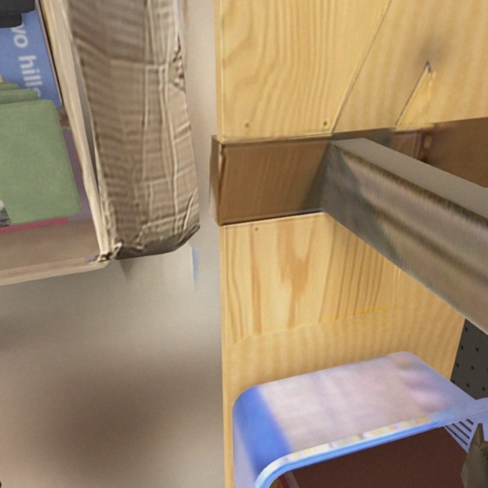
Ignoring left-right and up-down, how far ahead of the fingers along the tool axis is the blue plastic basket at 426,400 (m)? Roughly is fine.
0.25 m
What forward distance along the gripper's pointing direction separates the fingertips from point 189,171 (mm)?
377 mm
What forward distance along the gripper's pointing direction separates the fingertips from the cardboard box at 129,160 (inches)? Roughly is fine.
13 in
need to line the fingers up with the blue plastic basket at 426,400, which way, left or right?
right
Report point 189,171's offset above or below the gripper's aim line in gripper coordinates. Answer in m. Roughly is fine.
down by 0.07 m
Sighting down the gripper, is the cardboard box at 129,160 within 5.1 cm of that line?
no
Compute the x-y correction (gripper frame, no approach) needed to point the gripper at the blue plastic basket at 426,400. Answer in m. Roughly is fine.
right by 0.17 m; down by 0.24 m
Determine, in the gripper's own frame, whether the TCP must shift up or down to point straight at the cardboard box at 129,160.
down
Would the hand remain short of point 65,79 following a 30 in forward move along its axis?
no
